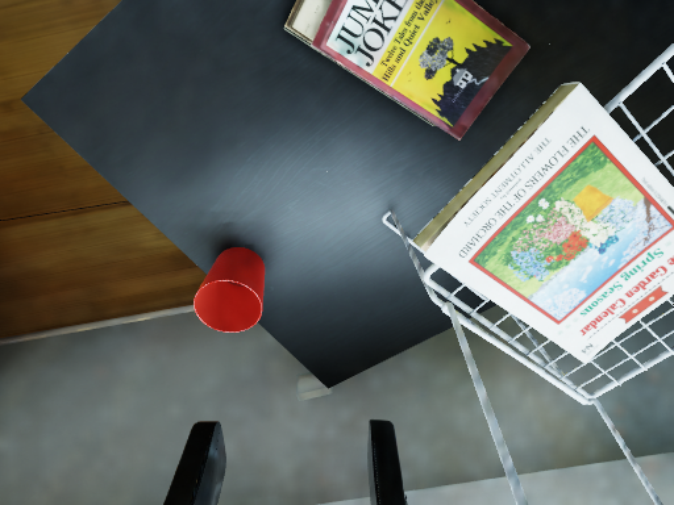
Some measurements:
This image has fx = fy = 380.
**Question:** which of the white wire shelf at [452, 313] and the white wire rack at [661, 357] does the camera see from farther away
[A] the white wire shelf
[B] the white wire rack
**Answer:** [B]

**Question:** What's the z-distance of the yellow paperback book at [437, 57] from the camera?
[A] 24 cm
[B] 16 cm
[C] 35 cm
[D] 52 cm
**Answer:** [C]

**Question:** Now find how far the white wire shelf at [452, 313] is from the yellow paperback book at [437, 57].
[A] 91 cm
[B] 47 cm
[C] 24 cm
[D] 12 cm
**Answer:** [C]

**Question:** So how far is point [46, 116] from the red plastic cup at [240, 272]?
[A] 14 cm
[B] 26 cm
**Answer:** [B]

